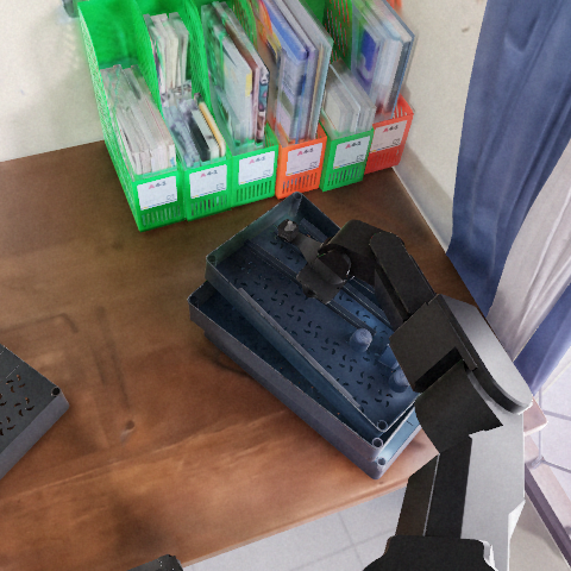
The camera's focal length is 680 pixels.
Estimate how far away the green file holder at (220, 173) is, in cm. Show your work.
Actual size ≈ 9.7 cm
Opposite edges: (183, 186), (231, 178)
Apparent size = √((231 − 183)² + (186 − 178)²) = 49 px
Distance from the camera = focal length × actual size ÷ apparent size = 680 × 9.7 ÷ 49 = 134.6 cm
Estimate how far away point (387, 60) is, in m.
1.307
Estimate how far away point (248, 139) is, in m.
1.334
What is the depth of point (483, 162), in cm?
104.5
